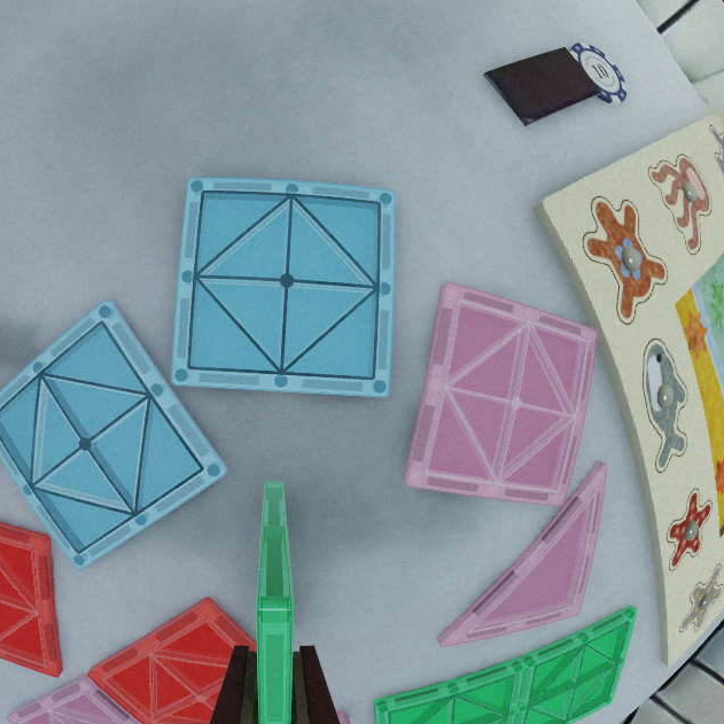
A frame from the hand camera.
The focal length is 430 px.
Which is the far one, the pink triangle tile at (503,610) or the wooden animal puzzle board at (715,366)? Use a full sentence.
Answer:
Between the pink triangle tile at (503,610) and the wooden animal puzzle board at (715,366), the one lying at greater depth is the wooden animal puzzle board.
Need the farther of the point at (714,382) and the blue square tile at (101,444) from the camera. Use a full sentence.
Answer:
Between the point at (714,382) and the blue square tile at (101,444), the one lying at greater depth is the point at (714,382).
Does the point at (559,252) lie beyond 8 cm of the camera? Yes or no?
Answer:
yes
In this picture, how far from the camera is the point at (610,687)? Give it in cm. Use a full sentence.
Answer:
In camera coordinates, the point at (610,687) has a depth of 17.9 cm.
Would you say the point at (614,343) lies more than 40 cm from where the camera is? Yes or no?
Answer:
no
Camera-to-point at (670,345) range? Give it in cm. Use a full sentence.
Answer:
The point at (670,345) lies at roughly 17.6 cm from the camera.
